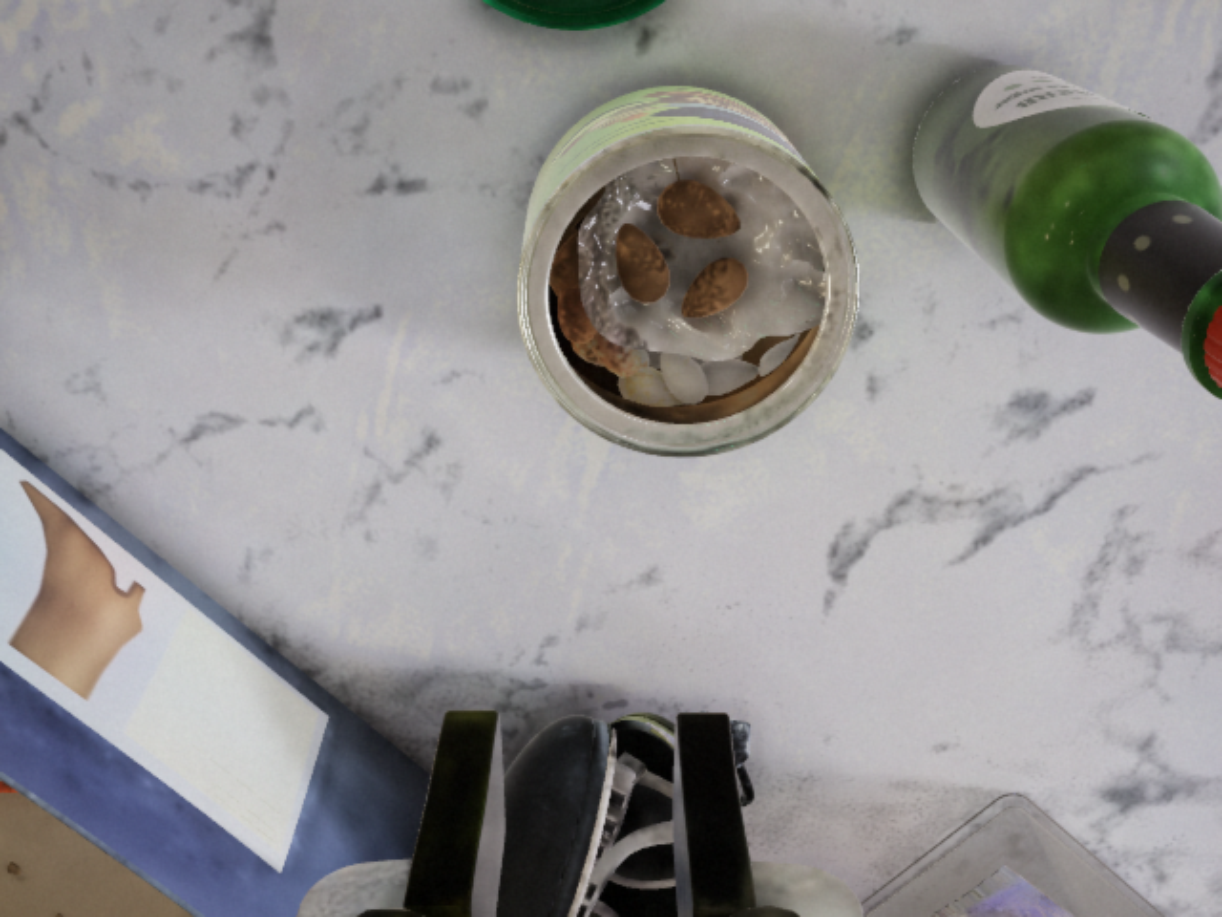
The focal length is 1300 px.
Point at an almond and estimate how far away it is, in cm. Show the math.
Pixel: (690, 211)
Edges: (656, 209), (732, 209)
Apparent size = 732 − 656 = 76 px
Real size ≈ 2.0 cm
Distance from the camera = focal length × real size / apparent size = 1300 × 2.0 / 76 = 34.2 cm
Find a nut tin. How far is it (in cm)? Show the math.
Pixel: (566, 264)
Edges: (688, 86), (688, 458)
Apparent size = 458 − 86 = 372 px
Real size ≈ 9.9 cm
Distance from the camera = focal length × real size / apparent size = 1300 × 9.9 / 372 = 34.6 cm
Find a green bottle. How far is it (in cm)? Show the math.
Pixel: (1070, 230)
Edges: (1044, 318), (1137, 113)
Apparent size = √((1137 − 1044)² + (318 − 113)²) = 225 px
Real size ≈ 4.8 cm
Distance from the camera = focal length × real size / apparent size = 1300 × 4.8 / 225 = 27.7 cm
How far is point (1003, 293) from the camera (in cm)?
39.4
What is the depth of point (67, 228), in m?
0.380
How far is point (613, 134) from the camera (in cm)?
32.0
